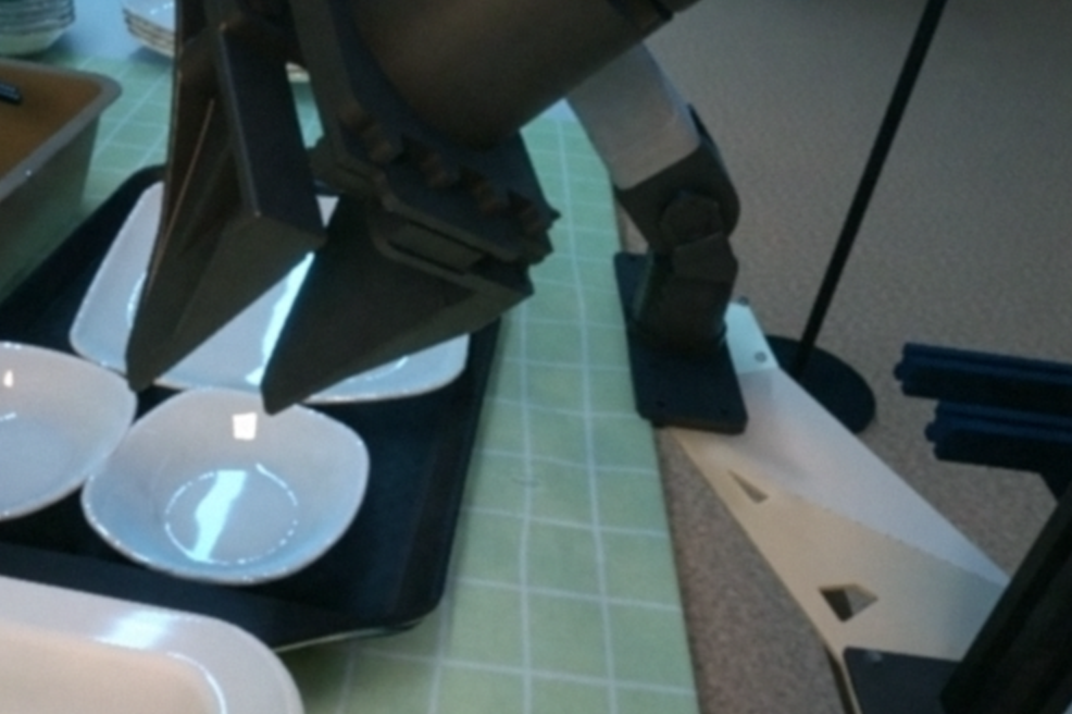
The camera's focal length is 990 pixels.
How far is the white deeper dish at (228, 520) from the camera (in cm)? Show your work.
Actual size ≈ 12.8 cm
Opposite edges: (102, 456), (353, 519)
Size in the image = √((353 - 102)² + (519 - 456)²) = 259 px
Distance = focal length · actual size / size in the image = 990 · 12.8 / 259 = 48.9 cm
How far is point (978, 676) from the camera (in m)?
0.44
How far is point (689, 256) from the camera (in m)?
0.61
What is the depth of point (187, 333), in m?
0.24
